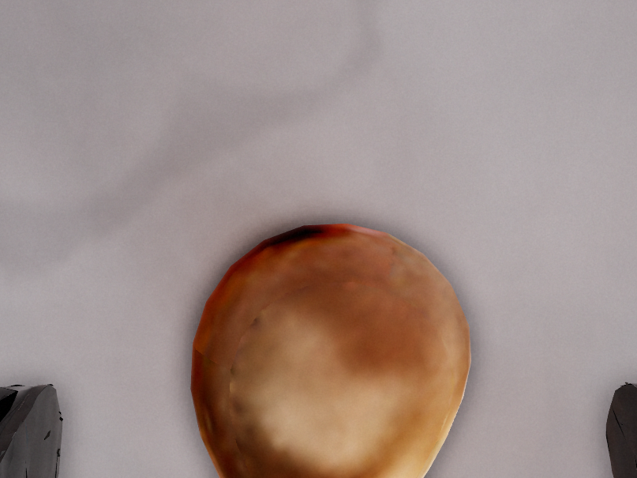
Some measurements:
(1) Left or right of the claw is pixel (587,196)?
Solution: right
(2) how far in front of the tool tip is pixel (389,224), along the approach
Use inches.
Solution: 0.8 inches
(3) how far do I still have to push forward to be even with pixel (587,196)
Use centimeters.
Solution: 2.2 centimeters
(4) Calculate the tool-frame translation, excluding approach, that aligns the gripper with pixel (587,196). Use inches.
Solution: right 1.3 inches; up 0.5 inches
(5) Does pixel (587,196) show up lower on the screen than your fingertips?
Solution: no
